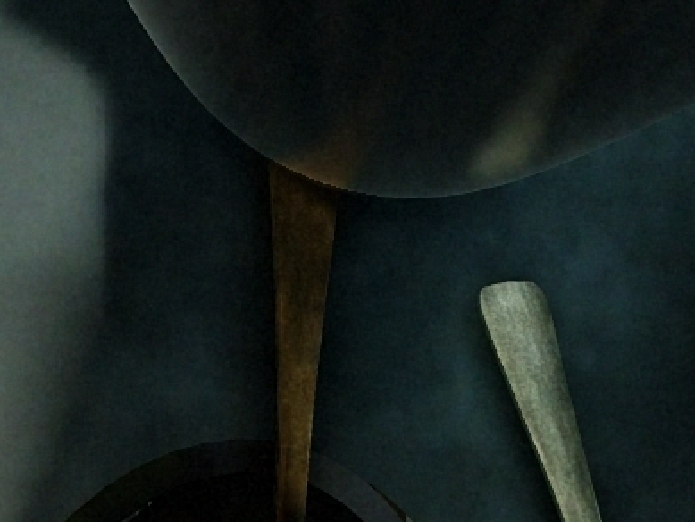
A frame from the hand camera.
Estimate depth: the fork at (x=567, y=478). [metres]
About 0.125 m

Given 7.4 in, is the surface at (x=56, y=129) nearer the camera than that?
Yes

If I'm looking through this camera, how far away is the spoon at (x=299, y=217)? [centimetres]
About 12.5 cm

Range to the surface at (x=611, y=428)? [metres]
About 0.144 m

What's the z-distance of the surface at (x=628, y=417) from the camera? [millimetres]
About 147 mm

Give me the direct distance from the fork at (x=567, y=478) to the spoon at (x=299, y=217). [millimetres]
About 87 mm

